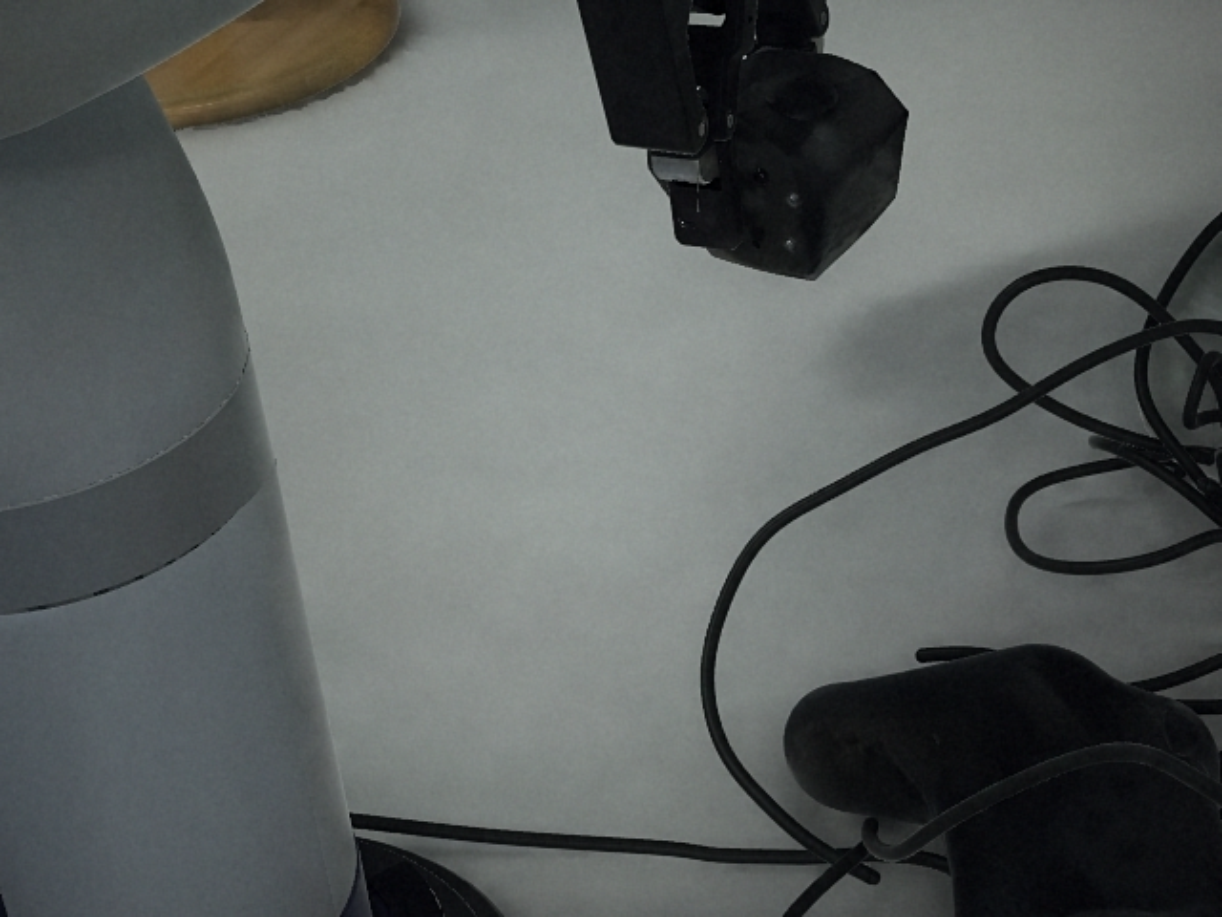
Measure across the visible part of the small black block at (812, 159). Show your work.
True size ≈ 7.1 cm
Endpoints: (791, 276), (832, 53)
Apparent size = √((832 − 791)² + (276 − 53)²) = 227 px
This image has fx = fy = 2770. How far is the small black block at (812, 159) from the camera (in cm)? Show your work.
Depth = focal length × true size / apparent size = 2770 × 7.1 / 227 = 86.6 cm
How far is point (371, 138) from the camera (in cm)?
106.3
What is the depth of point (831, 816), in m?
0.70
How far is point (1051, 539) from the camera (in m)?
0.80
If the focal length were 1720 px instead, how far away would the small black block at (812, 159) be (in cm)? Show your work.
Depth = focal length × true size / apparent size = 1720 × 7.1 / 227 = 53.8 cm
